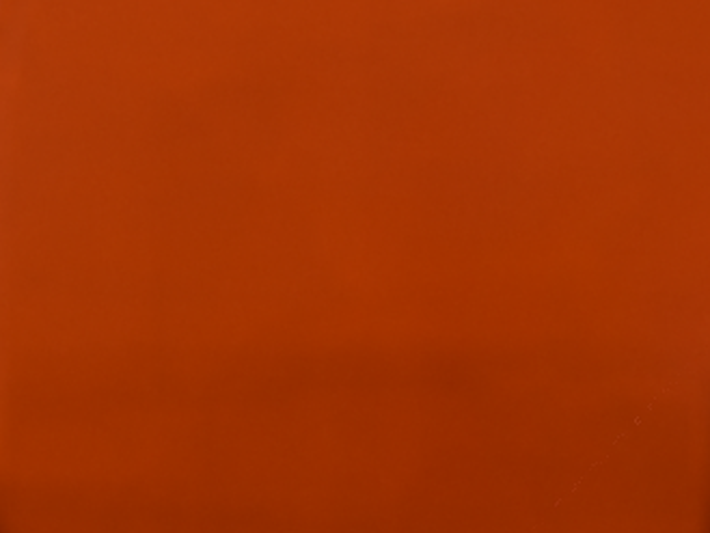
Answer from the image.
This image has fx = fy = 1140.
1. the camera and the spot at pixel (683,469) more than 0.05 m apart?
yes
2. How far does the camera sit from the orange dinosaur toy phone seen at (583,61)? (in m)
0.083 m
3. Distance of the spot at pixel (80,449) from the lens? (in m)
0.081 m
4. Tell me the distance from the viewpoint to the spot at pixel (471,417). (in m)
0.085 m
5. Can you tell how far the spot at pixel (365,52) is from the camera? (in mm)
81 mm
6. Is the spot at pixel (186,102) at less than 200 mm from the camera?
yes
